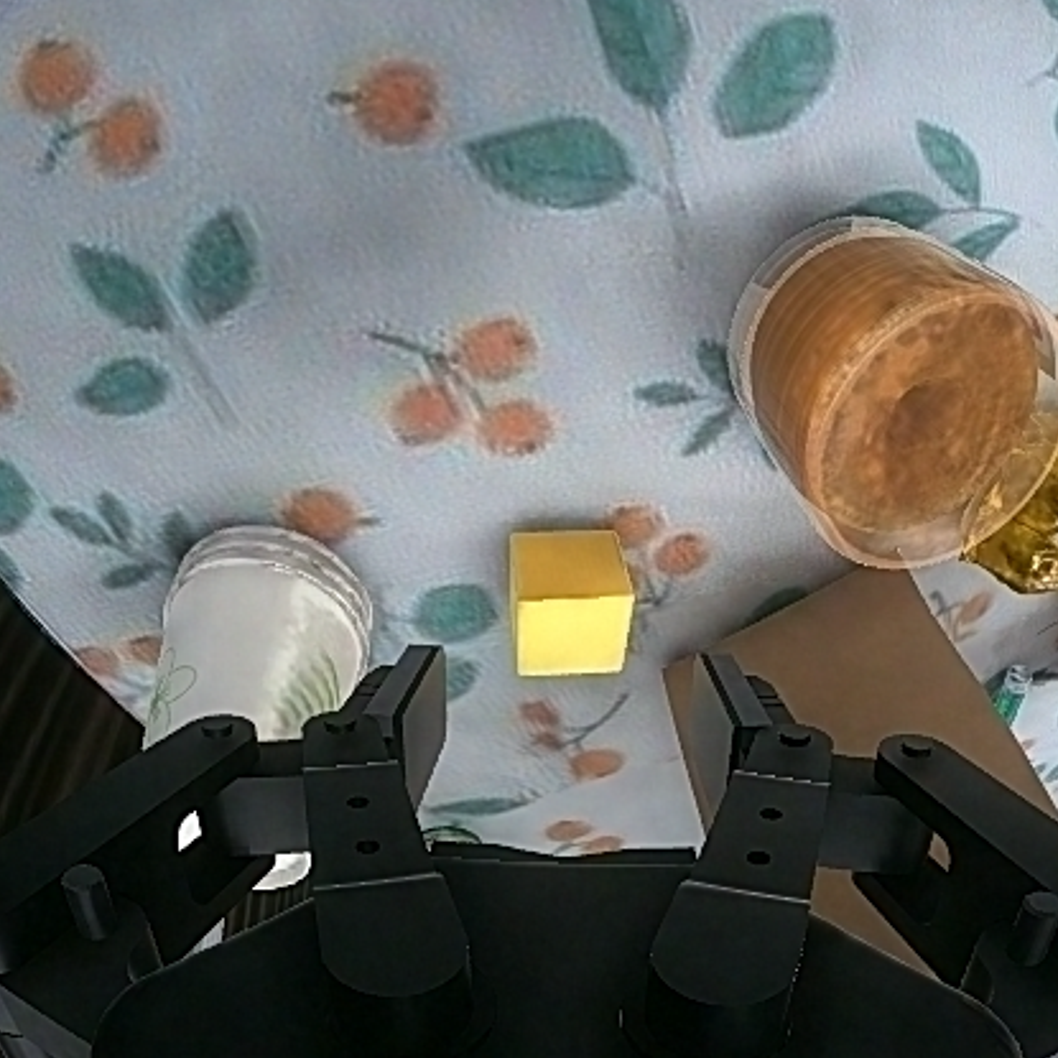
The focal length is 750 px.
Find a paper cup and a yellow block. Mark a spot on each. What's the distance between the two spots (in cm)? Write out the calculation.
Paper cup: at (261, 549), depth: about 22.5 cm
Yellow block: at (559, 618), depth: about 22.5 cm
Difference across the image: about 9.9 cm
Depth difference = 22.5 - 22.5 = 0.0 cm
Straight-line distance = sqrt(difference across the image^2 + depth difference^2) = sqrt(9.9^2 + 0.0^2) = 9.9 cm
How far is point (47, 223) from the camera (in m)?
0.167
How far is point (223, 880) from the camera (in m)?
0.089
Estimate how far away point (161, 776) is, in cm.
8.2
